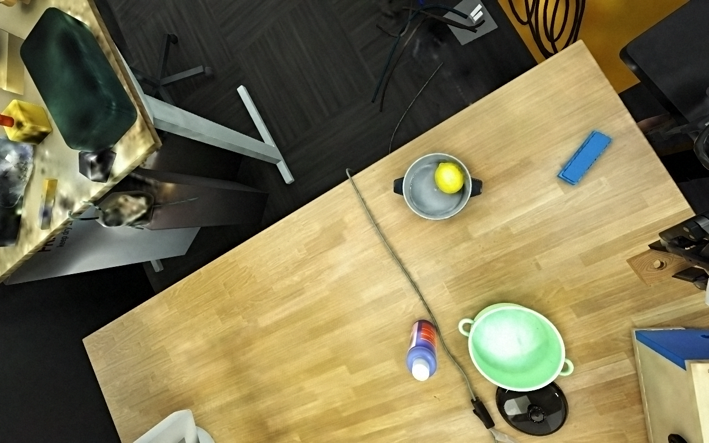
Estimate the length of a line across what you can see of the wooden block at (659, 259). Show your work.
True size ≈ 4.0 cm
Edge pixels: (655, 250), (667, 277)
Size in pixels = √((667 − 655)² + (277 − 250)²) = 30 px
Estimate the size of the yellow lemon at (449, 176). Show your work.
True size ≈ 5.8 cm
Edge pixels: (449, 162), (449, 193)
Size in pixels = 193 − 162 = 31 px
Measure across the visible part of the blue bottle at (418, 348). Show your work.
True size ≈ 5.1 cm
Edge pixels: (408, 348), (436, 348)
Size in pixels = 436 − 408 = 28 px
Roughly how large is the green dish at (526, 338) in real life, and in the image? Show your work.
True size ≈ 15.4 cm
Edge pixels: (475, 366), (555, 327)
Size in pixels = √((555 − 475)² + (366 − 327)²) = 89 px
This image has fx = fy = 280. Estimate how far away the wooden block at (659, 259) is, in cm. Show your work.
Distance from the camera = focal length × true size / size in pixels = 280 × 4.0 / 30 = 37.3 cm
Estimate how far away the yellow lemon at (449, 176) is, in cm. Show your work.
Distance from the camera = focal length × true size / size in pixels = 280 × 5.8 / 31 = 52.4 cm
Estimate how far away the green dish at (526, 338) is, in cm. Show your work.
Distance from the camera = focal length × true size / size in pixels = 280 × 15.4 / 89 = 48.4 cm
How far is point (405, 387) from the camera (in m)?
0.607
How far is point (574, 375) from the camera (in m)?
0.518
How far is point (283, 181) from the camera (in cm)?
152.1
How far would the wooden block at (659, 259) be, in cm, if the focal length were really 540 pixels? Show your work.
Distance from the camera = focal length × true size / size in pixels = 540 × 4.0 / 30 = 72.0 cm
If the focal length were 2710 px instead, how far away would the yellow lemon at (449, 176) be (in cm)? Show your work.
Distance from the camera = focal length × true size / size in pixels = 2710 × 5.8 / 31 = 507.0 cm
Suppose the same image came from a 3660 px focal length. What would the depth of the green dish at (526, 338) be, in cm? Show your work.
Distance from the camera = focal length × true size / size in pixels = 3660 × 15.4 / 89 = 633.3 cm
